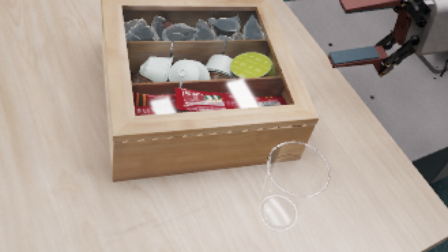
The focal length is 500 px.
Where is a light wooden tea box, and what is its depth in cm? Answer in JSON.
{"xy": [179, 106], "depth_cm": 56.1}
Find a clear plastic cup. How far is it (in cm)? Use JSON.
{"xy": [294, 160], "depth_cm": 56.5}
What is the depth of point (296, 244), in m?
0.56
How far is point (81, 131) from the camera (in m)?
0.59
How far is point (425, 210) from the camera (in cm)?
64.6
